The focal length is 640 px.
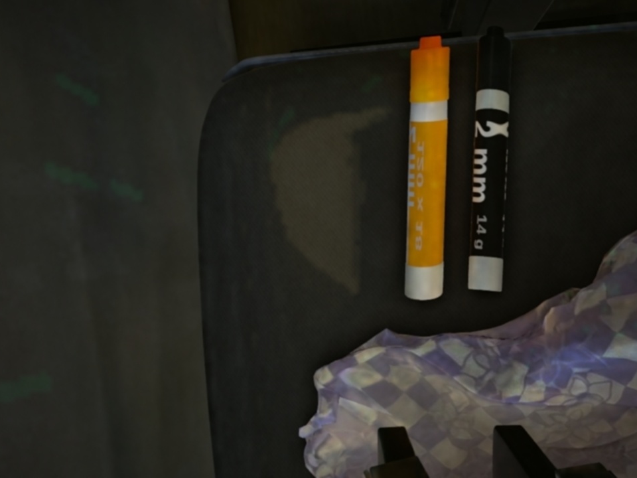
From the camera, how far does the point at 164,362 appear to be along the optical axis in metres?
0.583

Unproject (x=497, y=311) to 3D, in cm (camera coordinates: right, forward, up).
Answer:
(9.0, 32.0, -3.6)

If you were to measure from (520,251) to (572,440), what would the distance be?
0.297ft

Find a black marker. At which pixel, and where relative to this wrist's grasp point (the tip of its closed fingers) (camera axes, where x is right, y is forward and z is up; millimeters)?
(489, 81), offset (45, 131, 129)

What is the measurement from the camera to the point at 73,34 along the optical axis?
1.663 ft

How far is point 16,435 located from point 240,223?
17.5 cm

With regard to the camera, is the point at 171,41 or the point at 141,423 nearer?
the point at 141,423

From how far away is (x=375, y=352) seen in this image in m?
0.320

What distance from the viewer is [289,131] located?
325mm

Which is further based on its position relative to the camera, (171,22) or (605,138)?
(171,22)

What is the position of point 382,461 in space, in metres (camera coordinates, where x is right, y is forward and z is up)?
(0.015, 0.146, -0.051)

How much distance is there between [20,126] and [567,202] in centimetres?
33.2

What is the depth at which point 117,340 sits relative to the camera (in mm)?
498

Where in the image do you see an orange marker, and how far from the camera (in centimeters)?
(426,222), 30.6 centimeters

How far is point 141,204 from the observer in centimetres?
58.7

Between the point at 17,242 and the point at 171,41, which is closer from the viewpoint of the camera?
the point at 17,242

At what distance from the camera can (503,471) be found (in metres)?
0.151

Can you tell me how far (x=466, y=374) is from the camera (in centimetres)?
28.2

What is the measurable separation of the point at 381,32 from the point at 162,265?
0.631 metres
